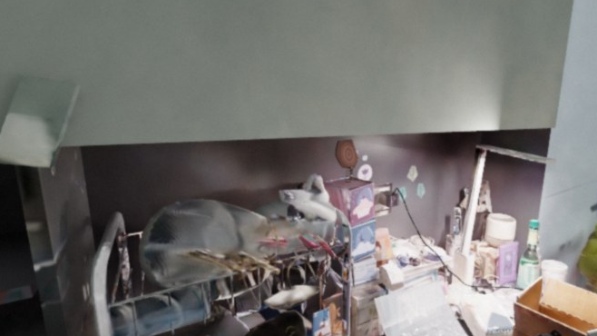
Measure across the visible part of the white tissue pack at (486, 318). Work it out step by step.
Real size: about 10.2 cm
Edges: (470, 330), (503, 308)
Apparent size = sqrt((503 - 470)^2 + (330 - 308)^2) = 40 px
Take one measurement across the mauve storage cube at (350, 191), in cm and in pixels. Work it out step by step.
Real size: about 18.1 cm
Edges: (335, 149), (361, 222)
Apparent size = sqrt((361 - 335)^2 + (222 - 149)^2) = 77 px
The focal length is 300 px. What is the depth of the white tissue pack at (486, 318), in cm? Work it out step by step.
Depth = focal length * real size / apparent size = 300 * 10.2 / 40 = 76.5 cm
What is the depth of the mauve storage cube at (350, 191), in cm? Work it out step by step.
Depth = focal length * real size / apparent size = 300 * 18.1 / 77 = 70.5 cm
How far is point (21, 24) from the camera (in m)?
0.302
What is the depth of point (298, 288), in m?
0.465
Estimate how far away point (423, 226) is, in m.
1.033
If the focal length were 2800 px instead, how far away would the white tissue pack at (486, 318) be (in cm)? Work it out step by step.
Depth = focal length * real size / apparent size = 2800 * 10.2 / 40 = 714.0 cm
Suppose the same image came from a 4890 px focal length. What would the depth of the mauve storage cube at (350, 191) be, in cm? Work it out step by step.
Depth = focal length * real size / apparent size = 4890 * 18.1 / 77 = 1149.5 cm
